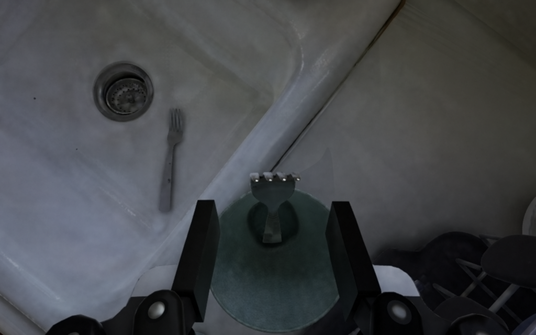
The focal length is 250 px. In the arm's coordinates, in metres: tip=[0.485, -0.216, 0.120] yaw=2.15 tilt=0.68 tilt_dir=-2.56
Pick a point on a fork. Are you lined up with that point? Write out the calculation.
Fork: at (271, 194)
Going straight down, the gripper lands at: (272, 201)
Error right in the picture ≈ 0.000 m
Error up in the picture ≈ 0.005 m
Picture right, in the arm's axes = (cos(yaw), sin(yaw)) = (cos(2.15), sin(2.15)) = (-0.547, 0.837)
Picture up, in the arm's axes = (-sin(yaw), cos(yaw)) = (-0.837, -0.547)
Move = error right × picture right + error up × picture up = 0.000 × (-0.547, 0.837) + 0.005 × (-0.837, -0.547) = (-0.004, -0.003) m
New position = tip + move = (0.485, -0.216) + (-0.004, -0.003) = (0.481, -0.219) m
Length of the move = √((-0.004)² + (-0.003)²) = 0.005 m
Lined up (within 0.02 m)? 0.005 < 0.02, so yes
